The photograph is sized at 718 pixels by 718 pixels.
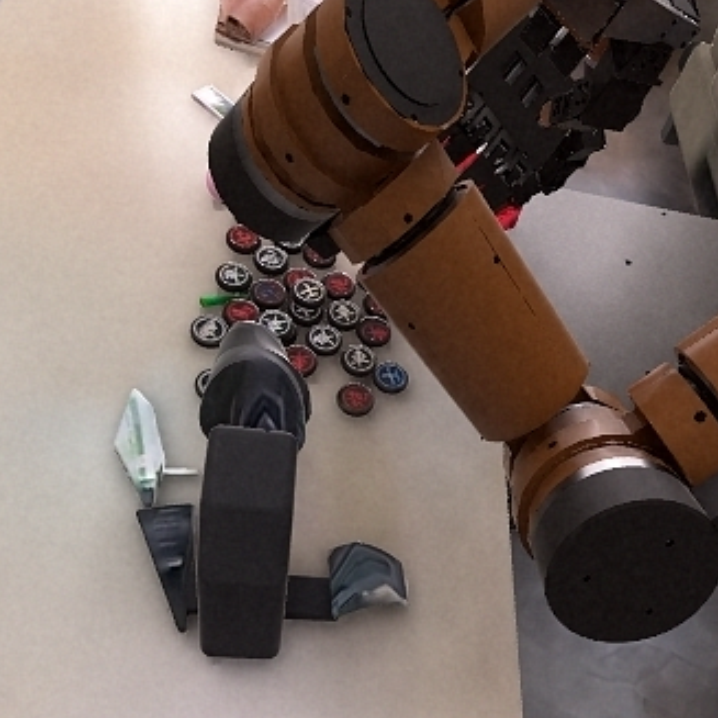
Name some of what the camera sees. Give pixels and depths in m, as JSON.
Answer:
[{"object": "white diamond-shaped block", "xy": [132, 444], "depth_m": 0.733}]

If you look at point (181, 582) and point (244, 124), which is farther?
point (181, 582)

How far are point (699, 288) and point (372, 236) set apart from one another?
944 mm

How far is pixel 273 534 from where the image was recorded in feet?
1.804

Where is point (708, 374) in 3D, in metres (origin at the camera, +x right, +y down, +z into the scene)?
(0.187, 0.011, 0.366)

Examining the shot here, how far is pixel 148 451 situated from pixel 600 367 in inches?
25.37

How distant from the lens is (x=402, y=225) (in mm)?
400

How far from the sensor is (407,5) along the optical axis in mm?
376

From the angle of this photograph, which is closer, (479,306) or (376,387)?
(479,306)

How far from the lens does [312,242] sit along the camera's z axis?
479 millimetres

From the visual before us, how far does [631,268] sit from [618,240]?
64 millimetres

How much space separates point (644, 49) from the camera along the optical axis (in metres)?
0.486

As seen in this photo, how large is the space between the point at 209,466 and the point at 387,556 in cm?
21.6

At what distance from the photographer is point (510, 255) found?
42.1cm

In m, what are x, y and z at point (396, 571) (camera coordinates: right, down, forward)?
(0.037, 0.218, 0.670)

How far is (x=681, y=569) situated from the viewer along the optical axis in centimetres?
34.3

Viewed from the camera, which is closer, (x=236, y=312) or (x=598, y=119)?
(x=598, y=119)

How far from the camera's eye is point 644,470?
1.182 ft
